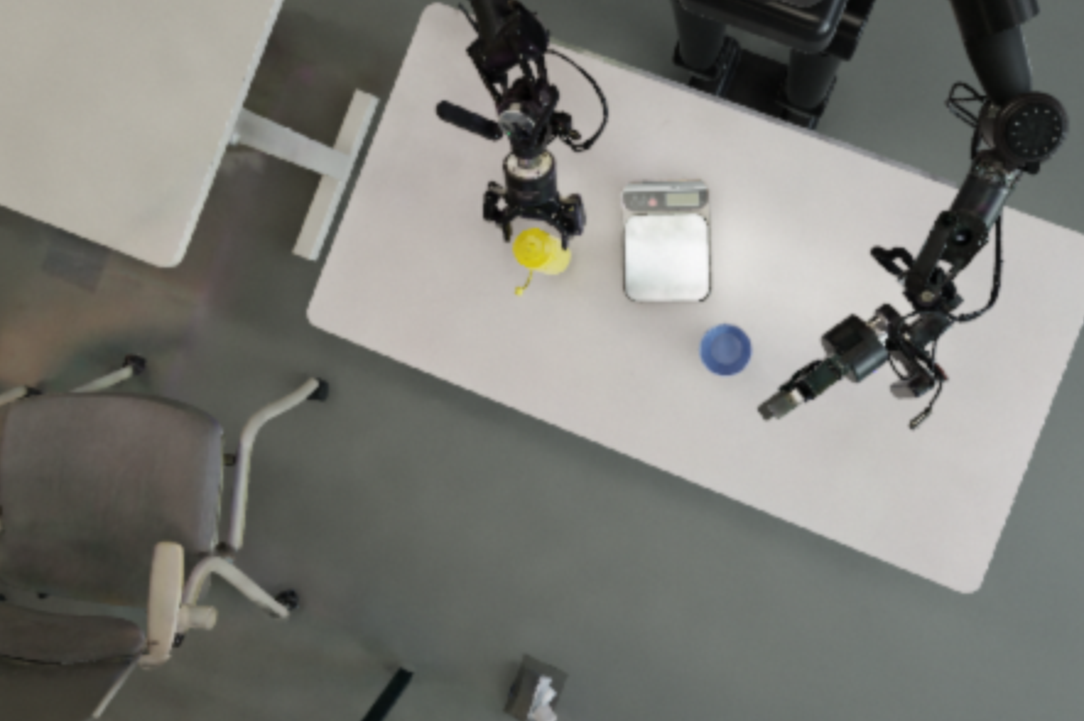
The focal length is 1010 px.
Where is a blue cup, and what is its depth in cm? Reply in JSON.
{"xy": [719, 356], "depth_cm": 165.6}
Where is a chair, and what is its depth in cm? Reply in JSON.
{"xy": [62, 459], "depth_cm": 210.0}
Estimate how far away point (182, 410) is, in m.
2.077
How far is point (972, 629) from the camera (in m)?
2.305
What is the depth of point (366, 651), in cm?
247.1
